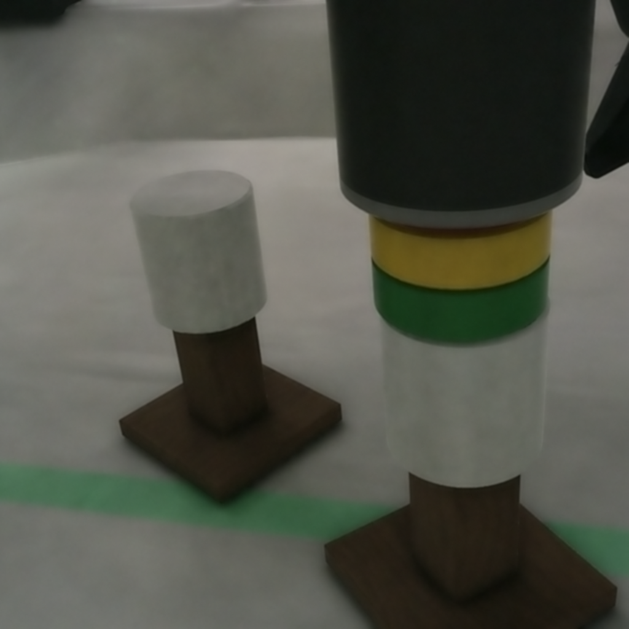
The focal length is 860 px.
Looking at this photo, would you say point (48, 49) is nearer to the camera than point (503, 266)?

no

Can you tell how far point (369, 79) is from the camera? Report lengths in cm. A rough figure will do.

16

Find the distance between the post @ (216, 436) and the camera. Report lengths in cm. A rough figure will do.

31

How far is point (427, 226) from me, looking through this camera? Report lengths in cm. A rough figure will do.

17

